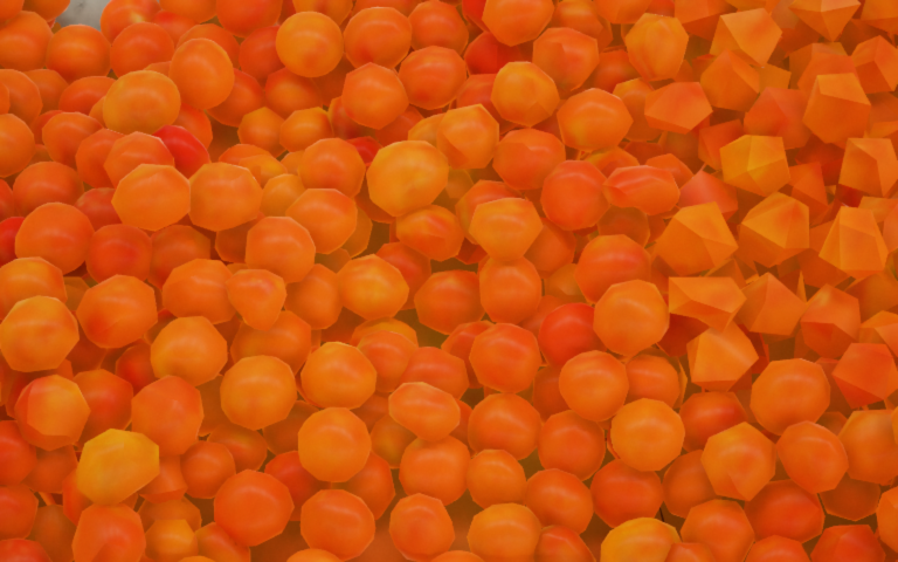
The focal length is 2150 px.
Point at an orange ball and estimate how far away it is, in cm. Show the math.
Pixel: (194, 69)
Endpoints: (186, 42), (217, 105)
Size in pixels = sqrt((217 - 186)^2 + (105 - 42)^2) = 70 px
Physical size ≈ 3.0 cm
Depth = focal length * physical size / size in pixels = 2150 * 3.0 / 70 = 92.1 cm
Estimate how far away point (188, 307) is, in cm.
85.1
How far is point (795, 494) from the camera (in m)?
0.824
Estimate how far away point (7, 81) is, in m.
0.933
